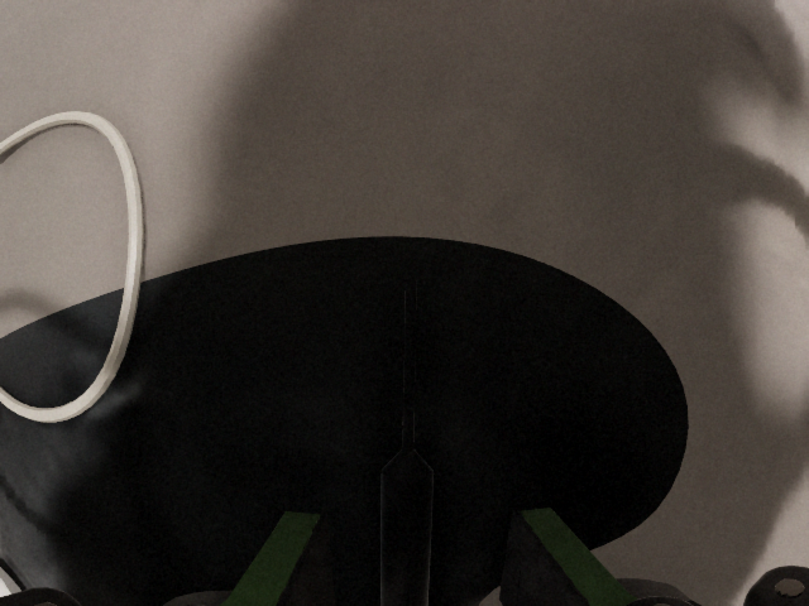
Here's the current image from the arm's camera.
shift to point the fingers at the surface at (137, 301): Left 7.0 cm and up 5.6 cm.
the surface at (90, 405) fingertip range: 9.1 cm.
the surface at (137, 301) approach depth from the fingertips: 0.6 cm.
